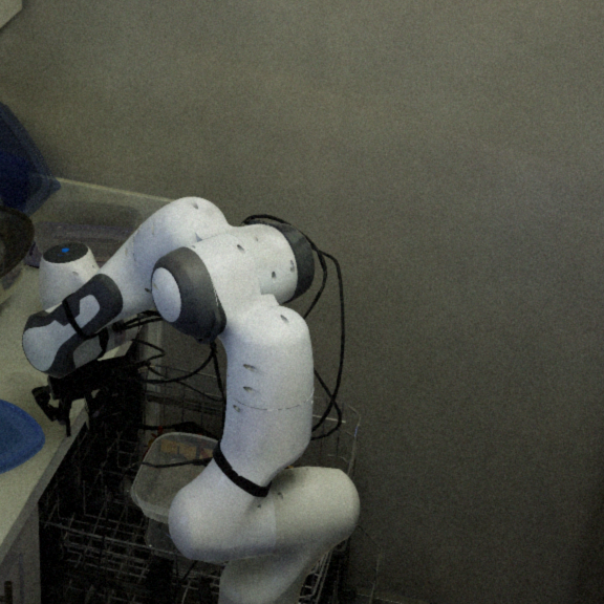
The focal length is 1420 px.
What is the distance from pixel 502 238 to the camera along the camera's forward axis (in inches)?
105.99

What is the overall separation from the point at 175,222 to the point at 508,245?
1045 millimetres

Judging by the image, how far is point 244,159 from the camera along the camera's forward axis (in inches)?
107.51

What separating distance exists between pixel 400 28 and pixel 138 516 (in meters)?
1.05

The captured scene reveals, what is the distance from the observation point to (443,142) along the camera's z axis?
2615 mm

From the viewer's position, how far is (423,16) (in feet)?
8.19

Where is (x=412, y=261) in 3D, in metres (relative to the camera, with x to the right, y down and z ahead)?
(0.215, -0.078, 2.765)

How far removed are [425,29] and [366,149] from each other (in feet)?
0.87

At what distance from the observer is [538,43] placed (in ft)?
8.11

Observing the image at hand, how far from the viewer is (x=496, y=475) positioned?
2.99m

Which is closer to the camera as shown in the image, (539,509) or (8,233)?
(8,233)

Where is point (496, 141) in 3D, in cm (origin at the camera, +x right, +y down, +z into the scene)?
(35.4, -29.3, 258.9)

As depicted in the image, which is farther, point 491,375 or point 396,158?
point 491,375

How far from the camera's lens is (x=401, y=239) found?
108.05 inches

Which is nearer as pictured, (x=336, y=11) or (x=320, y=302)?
(x=336, y=11)

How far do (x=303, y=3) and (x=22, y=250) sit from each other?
66.3cm

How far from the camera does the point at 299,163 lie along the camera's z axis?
270.7cm

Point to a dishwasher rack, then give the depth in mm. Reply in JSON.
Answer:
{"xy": [66, 475], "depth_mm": 2733}
